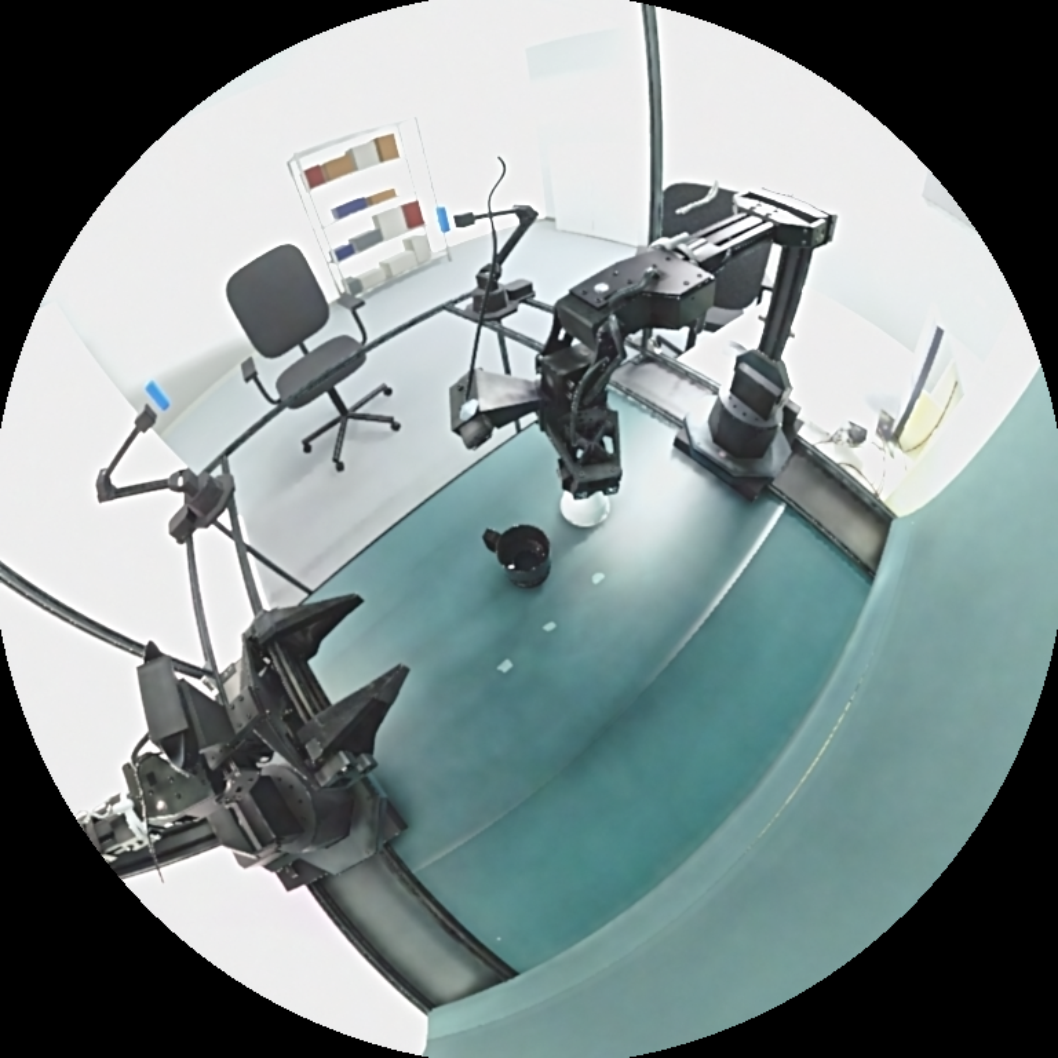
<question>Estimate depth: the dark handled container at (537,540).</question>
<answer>546mm</answer>
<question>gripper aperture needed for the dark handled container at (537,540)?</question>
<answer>78mm</answer>
